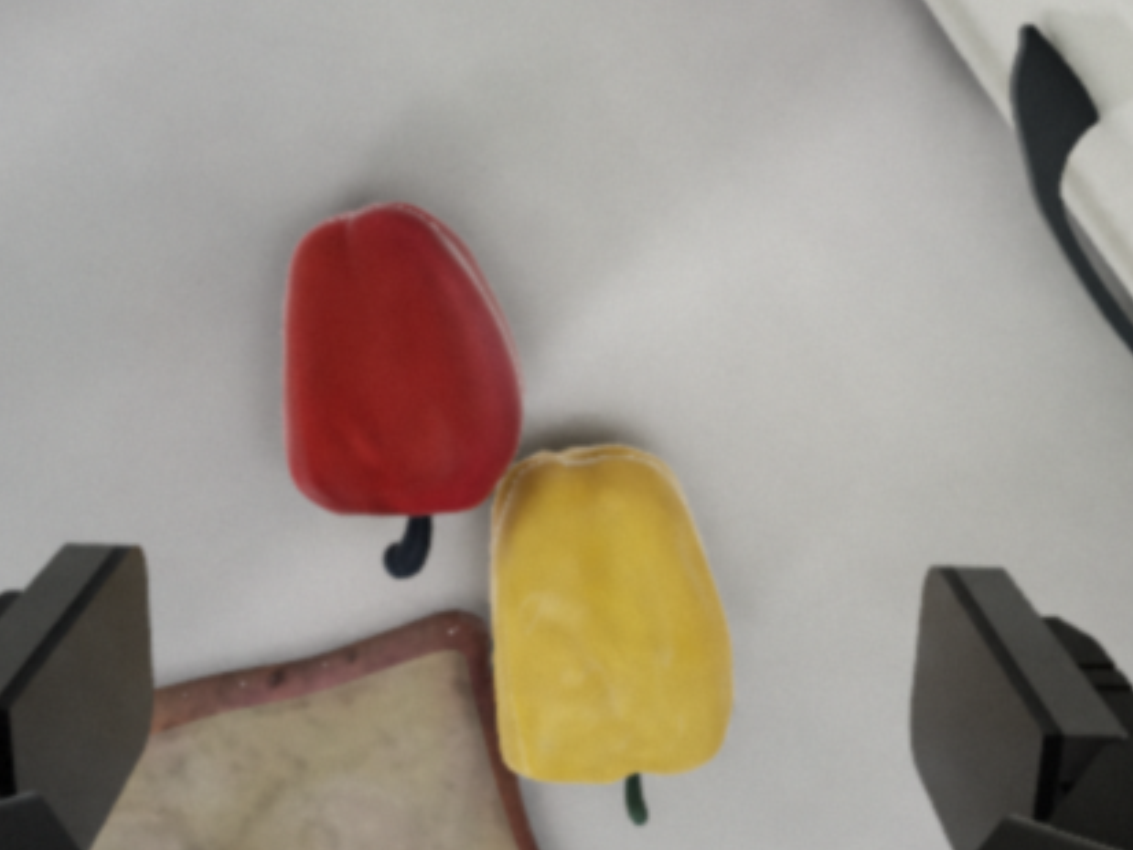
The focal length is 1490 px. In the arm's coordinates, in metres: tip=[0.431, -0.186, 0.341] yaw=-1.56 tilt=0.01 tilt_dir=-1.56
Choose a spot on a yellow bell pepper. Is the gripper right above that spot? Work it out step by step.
Yellow bell pepper: at (632, 560)
Where the gripper would land: (543, 219)
Offset right in the picture ≈ 0.024 m
Offset up in the picture ≈ -0.077 m
Picture right, in the arm's axes = (cos(yaw), sin(yaw)) = (cos(-1.56), sin(-1.56)) = (0.011, -1.000)
Picture up, in the arm's axes = (-sin(yaw), cos(yaw)) = (1.000, 0.011)
Move = offset right · picture right + offset up · picture up = 0.024 · (0.011, -1.000) + (-0.077) · (1.000, 0.011) = (-0.077, -0.025) m
Target = tip + move = (0.431, -0.186) + (-0.077, -0.025) = (0.354, -0.211) m
Length of the move = √((-0.077)² + (-0.025)²) = 0.081 m
Lined up (within 0.02 m)? 0.081 ≥ 0.02, so no
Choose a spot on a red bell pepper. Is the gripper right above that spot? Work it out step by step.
Red bell pepper: at (440, 393)
Where the gripper would land: (543, 219)
Offset right in the picture ≈ -0.024 m
Offset up in the picture ≈ -0.033 m
Picture right, in the arm's axes = (cos(yaw), sin(yaw)) = (cos(-1.56), sin(-1.56)) = (0.011, -1.000)
Picture up, in the arm's axes = (-sin(yaw), cos(yaw)) = (1.000, 0.011)
Move = offset right · picture right + offset up · picture up = -0.024 · (0.011, -1.000) + (-0.033) · (1.000, 0.011) = (-0.033, 0.024) m
Target = tip + move = (0.431, -0.186) + (-0.033, 0.024) = (0.398, -0.162) m
Length of the move = √((-0.033)² + 0.024²) = 0.041 m
Lined up (within 0.02 m)? 0.041 ≥ 0.02, so no
